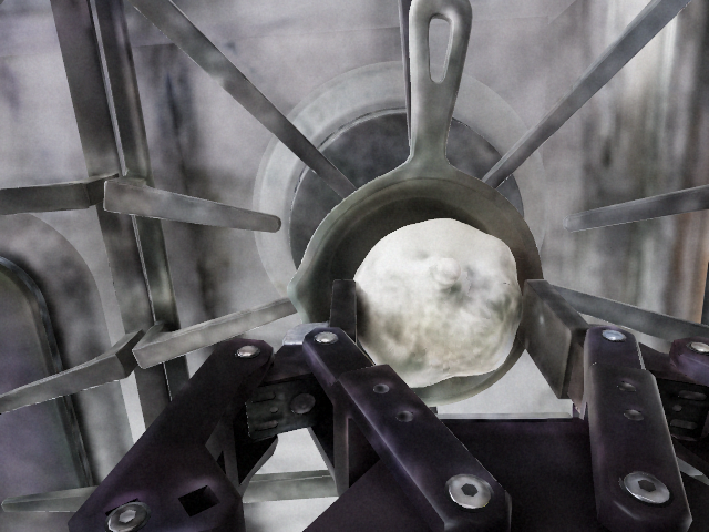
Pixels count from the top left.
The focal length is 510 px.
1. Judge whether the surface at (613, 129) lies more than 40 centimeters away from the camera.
No.
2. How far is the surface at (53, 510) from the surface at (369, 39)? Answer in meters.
0.282 meters.
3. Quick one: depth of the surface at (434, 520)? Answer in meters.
0.071 meters.
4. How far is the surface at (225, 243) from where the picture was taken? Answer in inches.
11.3 inches.
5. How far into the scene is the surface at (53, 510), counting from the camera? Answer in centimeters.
24.9 centimeters.
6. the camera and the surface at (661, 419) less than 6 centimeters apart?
No.
